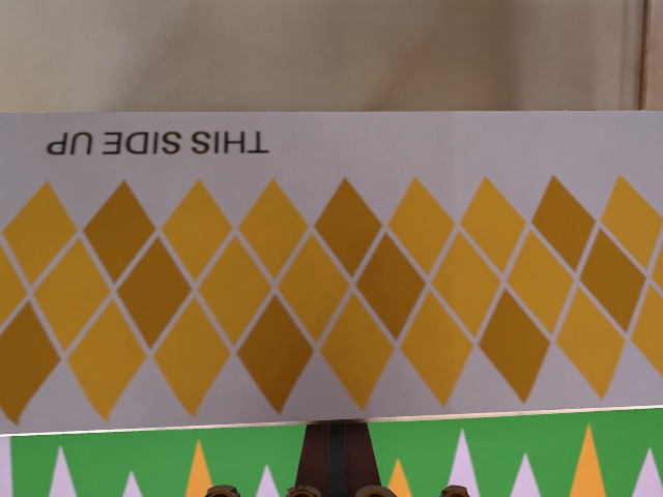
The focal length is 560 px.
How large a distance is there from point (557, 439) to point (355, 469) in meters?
0.106

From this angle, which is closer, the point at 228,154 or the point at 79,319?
the point at 79,319

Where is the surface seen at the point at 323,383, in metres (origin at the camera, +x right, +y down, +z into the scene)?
(-0.002, 0.039, 0.162)

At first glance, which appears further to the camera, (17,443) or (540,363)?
(17,443)

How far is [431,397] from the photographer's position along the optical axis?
6.39 inches

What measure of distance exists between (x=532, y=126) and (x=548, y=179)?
0.022 meters

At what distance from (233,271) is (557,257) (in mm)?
104

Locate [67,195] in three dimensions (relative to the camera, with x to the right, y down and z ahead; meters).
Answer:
(-0.084, -0.017, 0.179)

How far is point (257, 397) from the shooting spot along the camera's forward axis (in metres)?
0.159

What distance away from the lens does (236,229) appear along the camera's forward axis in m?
0.179

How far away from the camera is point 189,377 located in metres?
0.160

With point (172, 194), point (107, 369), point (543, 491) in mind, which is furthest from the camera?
point (543, 491)

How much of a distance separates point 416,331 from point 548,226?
2.32 inches

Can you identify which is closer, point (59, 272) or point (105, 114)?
point (59, 272)

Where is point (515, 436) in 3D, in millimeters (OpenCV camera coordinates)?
(69, 71, 211)

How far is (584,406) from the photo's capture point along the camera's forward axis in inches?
6.46

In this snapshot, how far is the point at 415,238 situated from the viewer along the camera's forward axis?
7.14 inches

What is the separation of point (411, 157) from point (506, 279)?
0.052 m

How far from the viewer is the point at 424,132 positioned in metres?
0.197

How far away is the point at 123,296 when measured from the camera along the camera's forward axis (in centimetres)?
16.8

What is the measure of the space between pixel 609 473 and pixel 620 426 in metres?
0.019

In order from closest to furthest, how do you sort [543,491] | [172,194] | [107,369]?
[107,369], [172,194], [543,491]

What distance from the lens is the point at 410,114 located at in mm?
200
